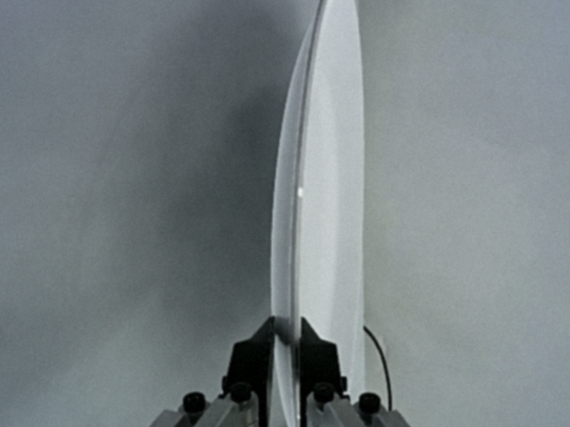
Input: i need the depth for the spot at pixel (113, 52)
In m, please. Return JSON.
Output: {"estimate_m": 0.237}
Input: does the camera sit more than 0.7 metres from the spot at pixel (176, 124)
Return JSON.
Output: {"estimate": false}
Input: Is the spot at pixel (272, 19) or is the spot at pixel (27, 41) the farther one from the camera? Return JSON.
Output: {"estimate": "spot at pixel (272, 19)"}
Input: Would you say the spot at pixel (26, 168) lies more than 0.08 metres from where the camera is? Return JSON.
Output: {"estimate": true}
